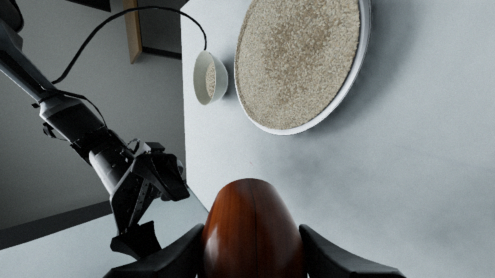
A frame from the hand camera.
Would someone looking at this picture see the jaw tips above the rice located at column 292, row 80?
no
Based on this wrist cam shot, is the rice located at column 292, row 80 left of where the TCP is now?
no
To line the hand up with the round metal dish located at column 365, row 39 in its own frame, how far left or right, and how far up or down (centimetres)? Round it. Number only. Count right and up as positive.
+11, +18
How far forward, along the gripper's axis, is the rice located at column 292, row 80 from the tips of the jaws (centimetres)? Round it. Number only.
10
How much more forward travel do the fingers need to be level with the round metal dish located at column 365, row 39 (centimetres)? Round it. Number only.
3
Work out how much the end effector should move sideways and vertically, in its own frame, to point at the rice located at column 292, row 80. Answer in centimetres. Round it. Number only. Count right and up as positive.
+6, +16
